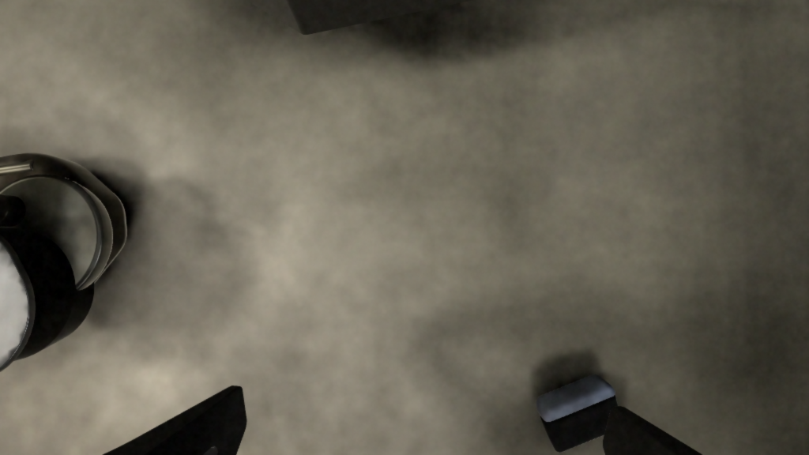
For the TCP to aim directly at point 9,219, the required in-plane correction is 14.3 centimeters left and 4.3 centimeters up.
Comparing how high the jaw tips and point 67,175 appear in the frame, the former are lower.
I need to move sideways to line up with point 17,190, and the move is 14.5 centimeters left.
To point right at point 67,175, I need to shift 13.7 centimeters left and 5.5 centimeters up.
